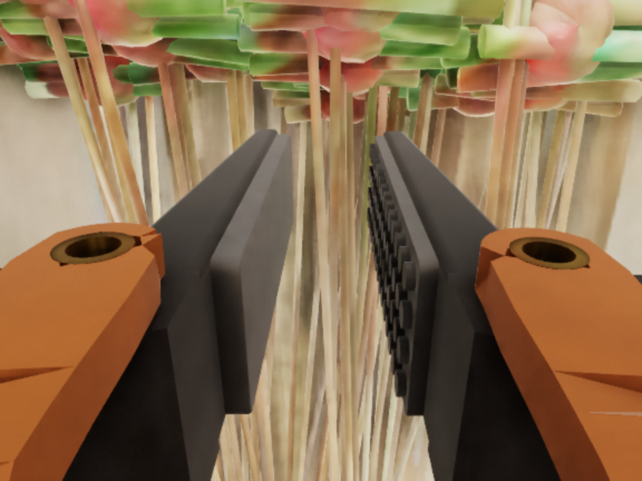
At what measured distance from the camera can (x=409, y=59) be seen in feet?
0.426

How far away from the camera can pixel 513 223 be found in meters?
0.178

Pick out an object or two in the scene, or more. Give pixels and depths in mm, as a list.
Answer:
- skewer (109, 198): 130 mm

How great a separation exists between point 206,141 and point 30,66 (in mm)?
62

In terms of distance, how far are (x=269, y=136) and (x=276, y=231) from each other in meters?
0.027

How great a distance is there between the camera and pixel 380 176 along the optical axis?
0.266 ft

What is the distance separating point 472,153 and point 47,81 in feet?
0.508

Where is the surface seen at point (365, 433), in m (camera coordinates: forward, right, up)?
(0.185, 0.017, -0.073)

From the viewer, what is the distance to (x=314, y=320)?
0.632 feet

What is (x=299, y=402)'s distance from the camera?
0.222 meters

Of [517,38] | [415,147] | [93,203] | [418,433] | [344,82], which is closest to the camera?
[415,147]

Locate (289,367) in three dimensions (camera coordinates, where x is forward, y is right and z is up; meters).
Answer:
(0.218, -0.014, -0.057)

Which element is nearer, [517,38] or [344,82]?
[517,38]

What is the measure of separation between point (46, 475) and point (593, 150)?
0.191 m

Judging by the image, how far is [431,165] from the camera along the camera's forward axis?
0.260 feet

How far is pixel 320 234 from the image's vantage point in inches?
5.24

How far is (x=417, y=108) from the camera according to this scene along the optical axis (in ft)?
0.534

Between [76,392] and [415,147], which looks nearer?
[76,392]
